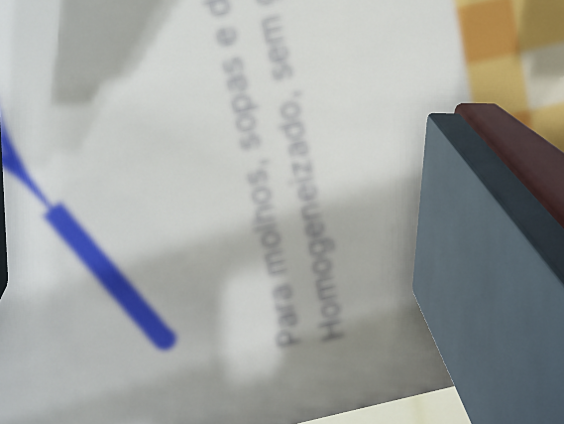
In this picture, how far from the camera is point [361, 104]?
about 12.6 cm
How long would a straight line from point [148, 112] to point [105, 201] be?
about 1.1 cm
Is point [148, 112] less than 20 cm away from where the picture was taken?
yep
